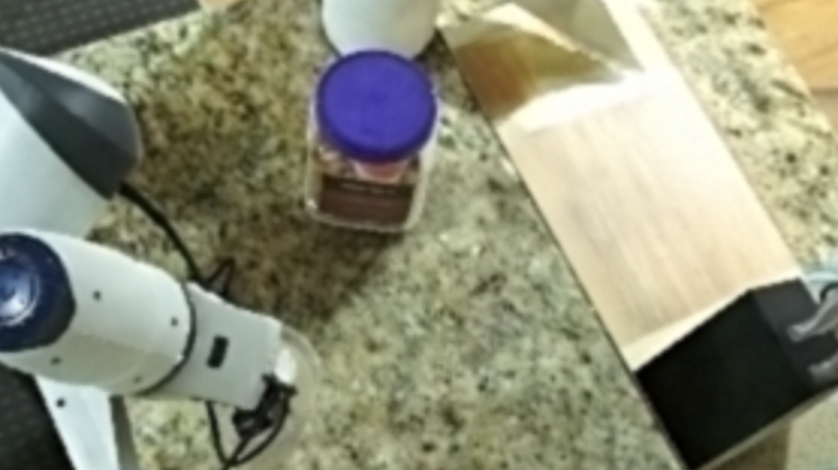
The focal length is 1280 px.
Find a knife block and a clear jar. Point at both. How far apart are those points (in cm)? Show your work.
Knife block: at (721, 414), depth: about 133.3 cm
Clear jar: at (390, 206), depth: about 128.2 cm
Offset across the image: about 40.0 cm
Depth offset = 133.3 - 128.2 = 5.1 cm
Straight-line distance = sqrt(offset across the image^2 + depth offset^2) = sqrt(40.0^2 + 5.1^2) = 40.3 cm
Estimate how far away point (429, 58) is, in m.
1.437
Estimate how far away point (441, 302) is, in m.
1.329
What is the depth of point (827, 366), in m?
1.273
